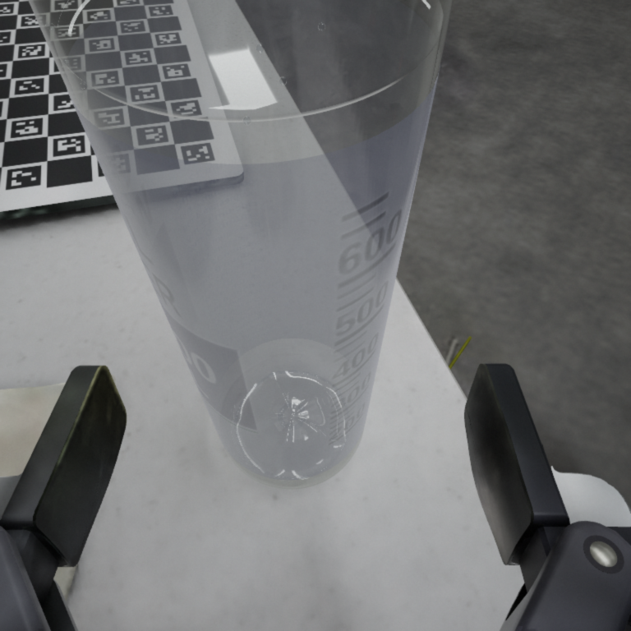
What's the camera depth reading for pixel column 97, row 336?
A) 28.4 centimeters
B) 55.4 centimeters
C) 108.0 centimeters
A
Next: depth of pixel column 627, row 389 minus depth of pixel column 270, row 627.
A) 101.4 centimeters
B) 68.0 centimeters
A
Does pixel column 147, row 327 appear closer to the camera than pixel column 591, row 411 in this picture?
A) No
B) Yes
B
